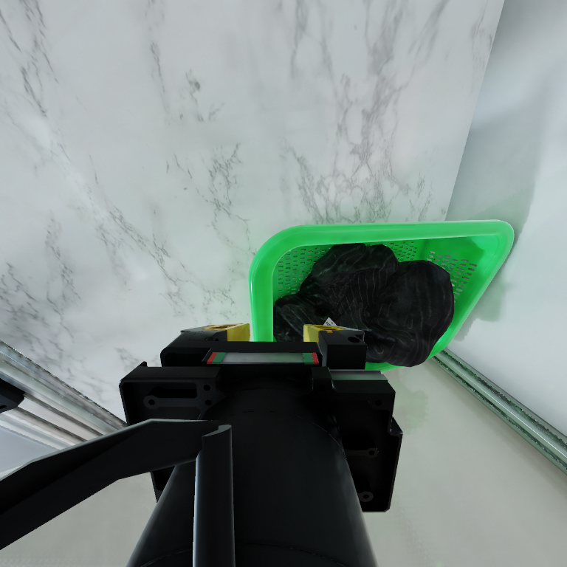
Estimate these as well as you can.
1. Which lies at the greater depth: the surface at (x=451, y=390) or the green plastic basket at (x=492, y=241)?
the surface at (x=451, y=390)
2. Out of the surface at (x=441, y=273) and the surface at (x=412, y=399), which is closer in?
the surface at (x=441, y=273)
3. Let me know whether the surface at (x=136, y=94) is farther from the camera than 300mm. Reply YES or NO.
NO
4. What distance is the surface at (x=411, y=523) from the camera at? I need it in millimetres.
243mm
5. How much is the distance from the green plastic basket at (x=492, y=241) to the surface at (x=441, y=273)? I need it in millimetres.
75mm
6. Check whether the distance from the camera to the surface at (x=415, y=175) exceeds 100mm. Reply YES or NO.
YES
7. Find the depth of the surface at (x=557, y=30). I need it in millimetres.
177mm
